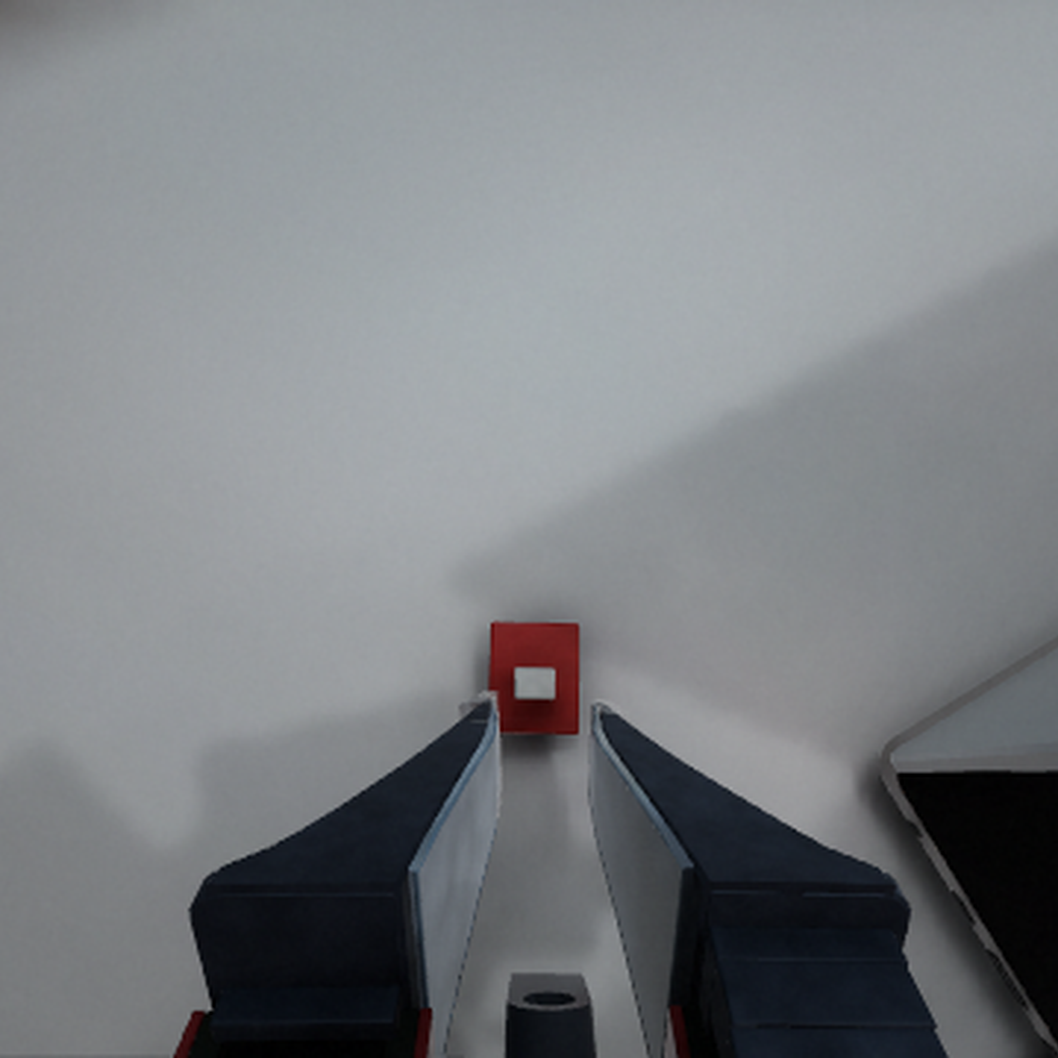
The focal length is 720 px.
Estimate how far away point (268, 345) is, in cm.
22.3
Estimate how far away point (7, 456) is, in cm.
21.6
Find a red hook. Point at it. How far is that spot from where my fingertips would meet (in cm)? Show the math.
Where the fingertips would meet: pixel (543, 719), depth ≈ 17.2 cm
Red hook: pixel (521, 656), depth ≈ 19.2 cm
Forward = object depth - fingertip depth = 19.2 - 17.2 = 2.0 cm
Right of the fingertips ≈ -0.6 cm
Down from the fingertips ≈ -1.1 cm
Total distance = √(forward² + right² + down²) = √(2.0² + (-0.6)² + (-1.1)²) = 2.4 cm
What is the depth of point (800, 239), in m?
0.232
